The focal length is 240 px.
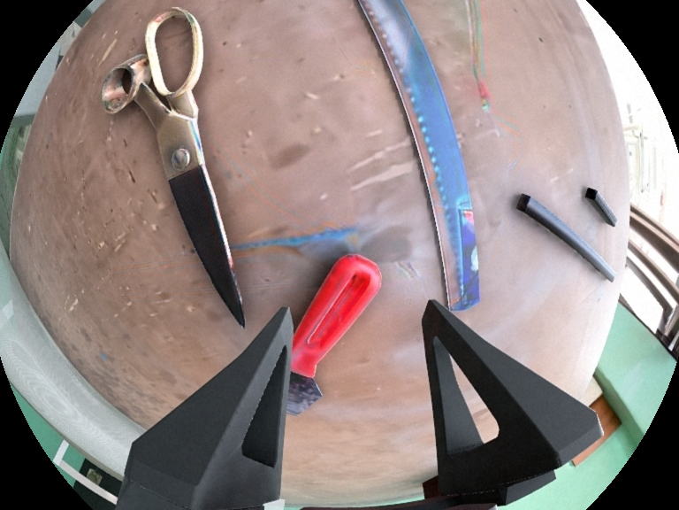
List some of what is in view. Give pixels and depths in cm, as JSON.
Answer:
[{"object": "scissors", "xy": [190, 206], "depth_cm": 11.6}, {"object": "long flat blue strip", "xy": [456, 236], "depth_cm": 13.7}, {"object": "red handled scraper", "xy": [324, 325], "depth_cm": 15.0}]

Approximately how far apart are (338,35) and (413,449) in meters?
0.461

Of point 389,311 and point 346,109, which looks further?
point 389,311

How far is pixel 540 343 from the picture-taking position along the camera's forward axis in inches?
7.36

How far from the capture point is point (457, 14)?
0.266ft

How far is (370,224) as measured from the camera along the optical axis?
0.137 metres

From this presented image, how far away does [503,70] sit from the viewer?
94 mm

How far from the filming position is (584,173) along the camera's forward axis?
4.58 inches

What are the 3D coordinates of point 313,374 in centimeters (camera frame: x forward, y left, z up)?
(17.2, 2.0, -9.1)

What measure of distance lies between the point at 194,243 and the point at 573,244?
0.269m

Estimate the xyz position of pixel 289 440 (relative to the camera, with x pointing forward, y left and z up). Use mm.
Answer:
(254, 66, -245)

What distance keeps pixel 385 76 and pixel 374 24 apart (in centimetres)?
3.3

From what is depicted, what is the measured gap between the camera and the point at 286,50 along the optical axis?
3.76 inches

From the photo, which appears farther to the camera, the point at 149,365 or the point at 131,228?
the point at 149,365

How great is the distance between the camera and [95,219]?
129 millimetres

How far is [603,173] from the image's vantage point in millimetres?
114

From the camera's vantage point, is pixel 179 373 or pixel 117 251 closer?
pixel 117 251

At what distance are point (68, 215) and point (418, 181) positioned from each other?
0.987 feet
